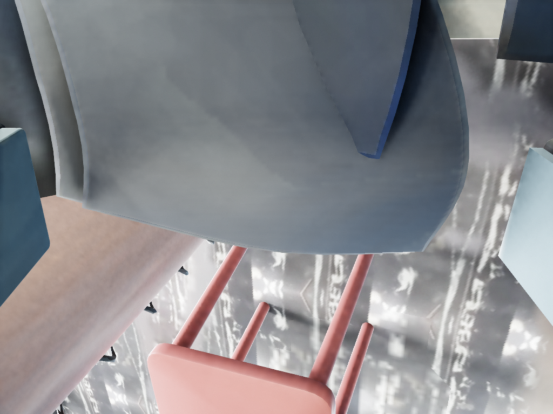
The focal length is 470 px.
[request] Figure out whether the point at x=430, y=194 or the stool at x=218, y=386 is nearer the camera.
[reply] The point at x=430, y=194 is the nearer one.
[request] I need to know which is nearer the camera, the point at x=19, y=229 or the point at x=97, y=335.
[reply] It looks like the point at x=19, y=229 is nearer.
[request] Depth estimate for the point at x=291, y=79, please.
[reply] About 7.9 centimeters from the camera.
